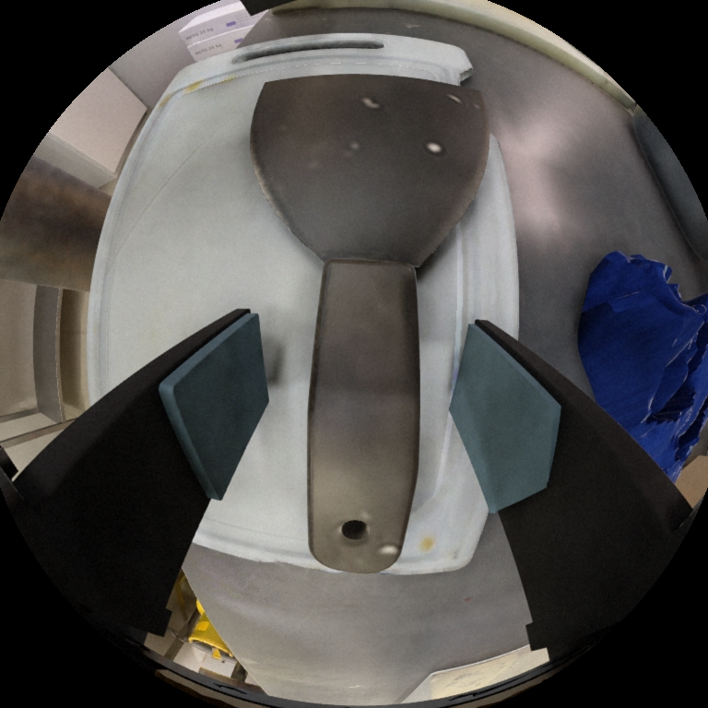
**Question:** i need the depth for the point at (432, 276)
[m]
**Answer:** about 0.081 meters

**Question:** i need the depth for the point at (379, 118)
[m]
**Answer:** about 0.068 meters

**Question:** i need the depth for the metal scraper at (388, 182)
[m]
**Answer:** about 0.070 meters

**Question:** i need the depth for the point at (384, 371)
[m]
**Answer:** about 0.065 meters

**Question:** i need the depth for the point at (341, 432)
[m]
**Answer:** about 0.066 meters

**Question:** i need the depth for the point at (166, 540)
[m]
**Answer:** about 0.027 meters

